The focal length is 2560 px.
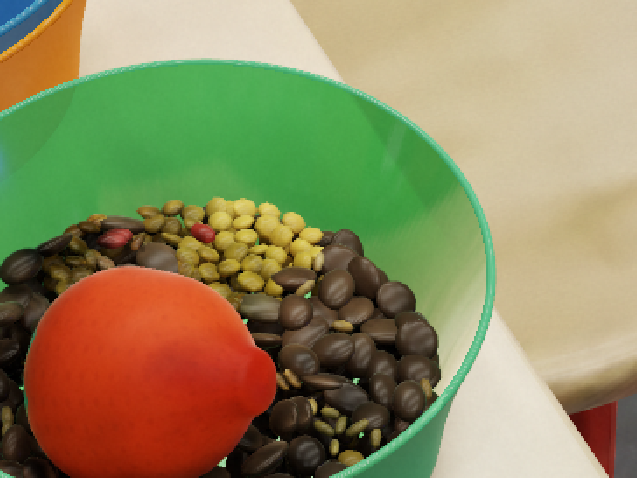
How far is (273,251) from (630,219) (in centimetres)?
47.3

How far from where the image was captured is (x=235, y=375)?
1.591 ft

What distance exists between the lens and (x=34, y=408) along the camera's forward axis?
494 mm

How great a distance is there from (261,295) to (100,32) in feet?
0.376

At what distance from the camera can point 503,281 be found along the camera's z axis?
975mm

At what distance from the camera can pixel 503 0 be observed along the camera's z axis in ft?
3.558

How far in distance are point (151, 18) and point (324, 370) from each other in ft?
0.442

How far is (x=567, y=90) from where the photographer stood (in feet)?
3.433

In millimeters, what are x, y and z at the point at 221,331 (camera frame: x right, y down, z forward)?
(-19, 18, 490)

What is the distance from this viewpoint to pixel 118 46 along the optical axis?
61.8 centimetres

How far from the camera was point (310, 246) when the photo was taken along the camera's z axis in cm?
54.3

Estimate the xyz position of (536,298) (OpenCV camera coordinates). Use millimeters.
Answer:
(82, 23, 969)

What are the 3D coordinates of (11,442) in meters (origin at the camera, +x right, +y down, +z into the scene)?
(-0.060, 0.040, 0.506)

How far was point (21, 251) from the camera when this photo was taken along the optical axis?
53.8 centimetres

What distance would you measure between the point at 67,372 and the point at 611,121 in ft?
1.887

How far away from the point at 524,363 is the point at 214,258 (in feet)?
0.229

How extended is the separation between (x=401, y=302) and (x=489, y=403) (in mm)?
29

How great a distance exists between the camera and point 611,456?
1.470 meters
